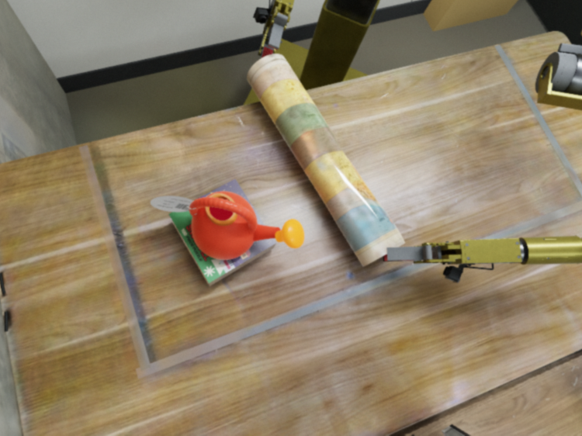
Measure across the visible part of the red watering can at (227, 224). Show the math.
Actual size ≈ 12.5 cm
Endpoints: (225, 191), (230, 259)
Size in the image = √((230 − 225)² + (259 − 191)²) = 68 px
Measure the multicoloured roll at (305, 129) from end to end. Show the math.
Actual size ≈ 47.5 cm
Endpoints: (261, 58), (384, 255)
Size in the image = √((384 − 261)² + (255 − 58)²) = 232 px
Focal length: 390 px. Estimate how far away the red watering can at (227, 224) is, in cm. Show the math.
Distance from the camera = focal length × actual size ÷ size in the image = 390 × 12.5 ÷ 68 = 71.7 cm
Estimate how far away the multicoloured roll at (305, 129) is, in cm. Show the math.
Distance from the camera = focal length × actual size ÷ size in the image = 390 × 47.5 ÷ 232 = 79.8 cm
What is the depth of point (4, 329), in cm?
71.6
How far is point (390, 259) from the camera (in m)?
0.705
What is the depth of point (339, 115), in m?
0.928
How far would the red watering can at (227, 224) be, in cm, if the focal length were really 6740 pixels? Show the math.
Distance from the camera = focal length × actual size ÷ size in the image = 6740 × 12.5 ÷ 68 = 1239.0 cm
